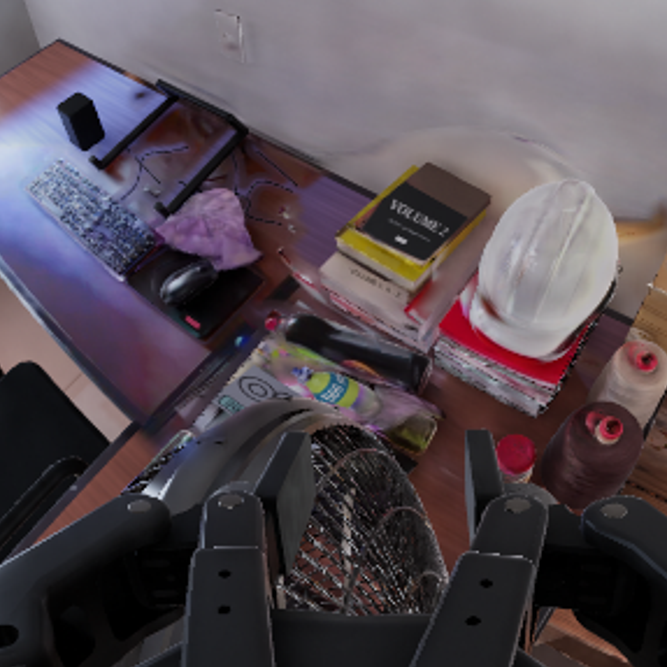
Input: Estimate the distance between the camera and the point at (458,187). (Unit: centimetres) Number only.
Output: 105
Input: Checking: how far is the white hard hat at (558,270) from my camera right now? (Unit: centimetres) Number only.
Output: 75
Input: Tell me the distance from the camera to the point at (29,452). (Unit: centimetres) Number only.
Output: 144
Input: I need to know: is the point at (203,535) over 6 centimeters from the camera? Reply YES or NO.
Output: YES.
Input: depth from camera for the point at (610,405)
(Unit: centimetres) Number only.
Output: 78
Input: What depth would a depth sensor at the camera report for the point at (305,493)? (Unit: centimetres) Number only.
Output: 15
Input: How far into the scene is the point at (19,403), counting from the camera? (Unit: centimetres) Number only.
Output: 152
